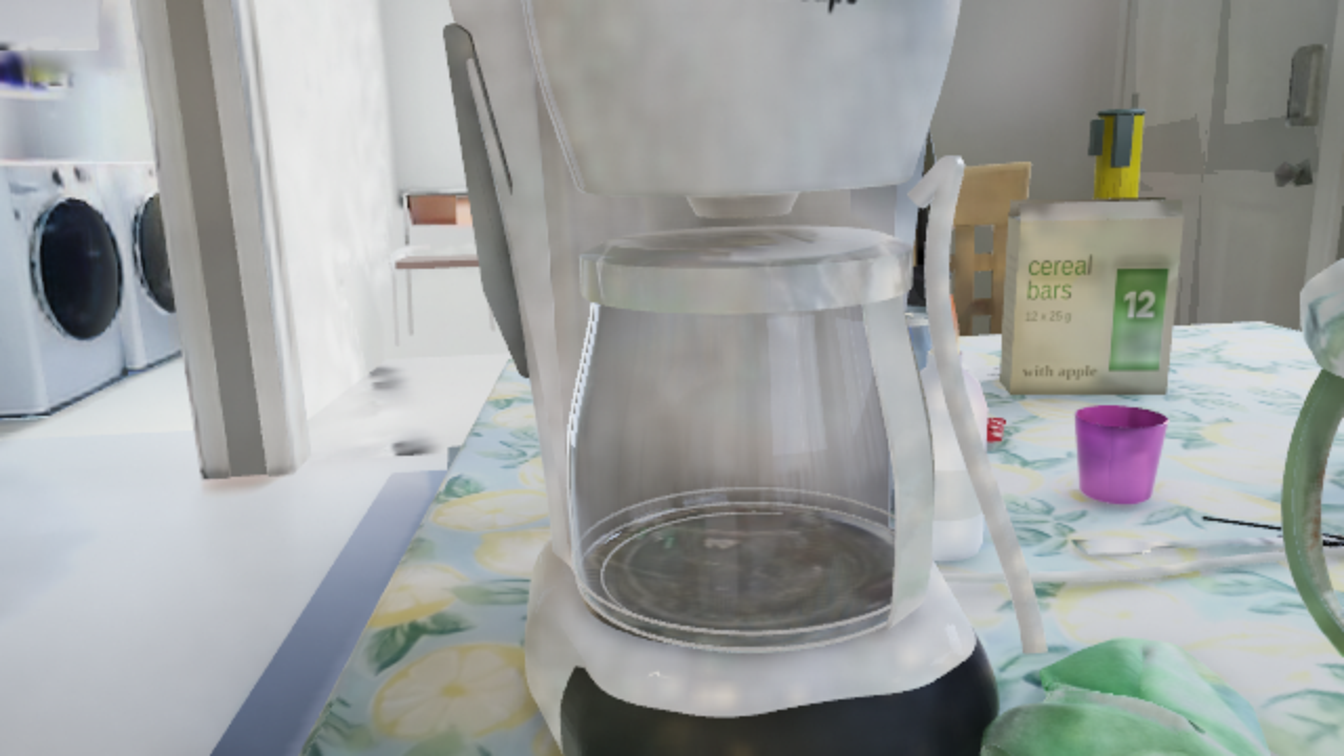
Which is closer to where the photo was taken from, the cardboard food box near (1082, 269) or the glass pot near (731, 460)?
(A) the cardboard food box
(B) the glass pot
B
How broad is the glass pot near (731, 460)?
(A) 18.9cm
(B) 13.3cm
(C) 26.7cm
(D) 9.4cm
B
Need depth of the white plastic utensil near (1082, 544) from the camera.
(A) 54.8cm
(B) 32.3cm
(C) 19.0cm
A
